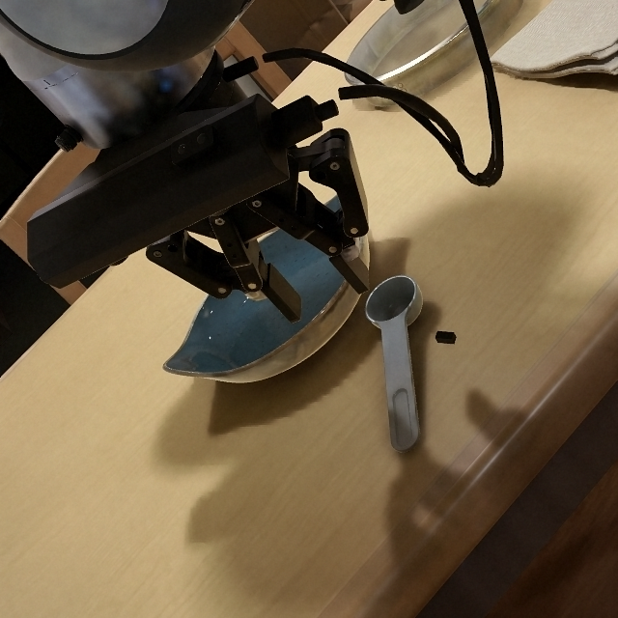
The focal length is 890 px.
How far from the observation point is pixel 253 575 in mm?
548

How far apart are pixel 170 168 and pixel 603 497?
118.5 cm

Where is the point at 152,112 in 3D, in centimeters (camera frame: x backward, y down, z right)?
(-41.7, -9.2, -7.4)

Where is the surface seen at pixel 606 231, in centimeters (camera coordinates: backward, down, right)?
(-56.0, -4.9, 18.8)

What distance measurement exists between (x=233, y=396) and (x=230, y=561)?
6.68 inches

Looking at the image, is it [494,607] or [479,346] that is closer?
[479,346]

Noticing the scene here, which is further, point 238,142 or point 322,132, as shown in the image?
point 322,132

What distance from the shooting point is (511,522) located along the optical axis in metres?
0.541

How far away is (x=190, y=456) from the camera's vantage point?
69.2 cm

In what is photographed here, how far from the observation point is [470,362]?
556 millimetres

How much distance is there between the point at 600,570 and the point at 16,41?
1179 millimetres

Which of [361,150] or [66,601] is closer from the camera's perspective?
[66,601]

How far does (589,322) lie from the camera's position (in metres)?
0.514

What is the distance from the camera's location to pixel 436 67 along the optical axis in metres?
0.861

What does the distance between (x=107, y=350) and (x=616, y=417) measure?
56.5cm

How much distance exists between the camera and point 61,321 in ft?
3.644

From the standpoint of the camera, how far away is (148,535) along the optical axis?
653 mm
